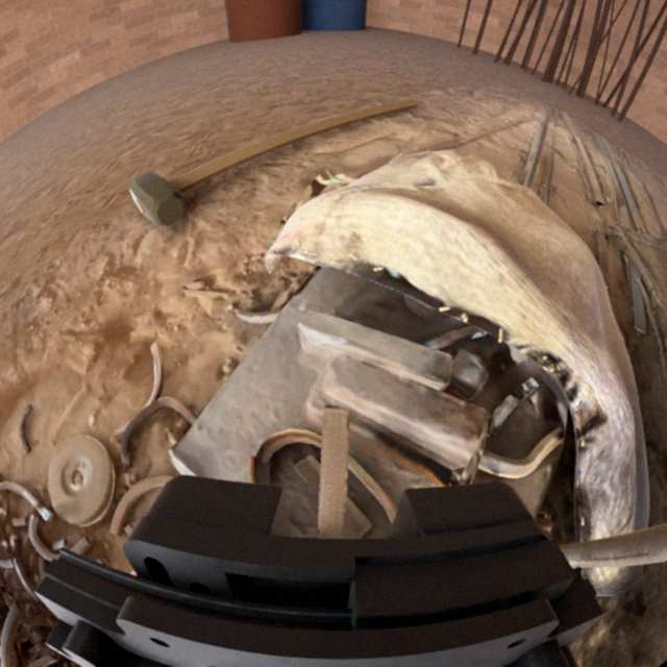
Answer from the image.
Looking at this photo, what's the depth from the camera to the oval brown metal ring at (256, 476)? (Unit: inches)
It's about 7.1 in away.

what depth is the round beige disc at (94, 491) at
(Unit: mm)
234 mm.

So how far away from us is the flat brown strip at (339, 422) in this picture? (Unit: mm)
It's roughly 171 mm from the lens.

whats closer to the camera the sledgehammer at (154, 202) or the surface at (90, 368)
the surface at (90, 368)

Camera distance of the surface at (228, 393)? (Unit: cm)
It's roughly 24.5 cm from the lens.

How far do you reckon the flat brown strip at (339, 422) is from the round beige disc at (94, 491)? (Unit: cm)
approx 26.3 cm

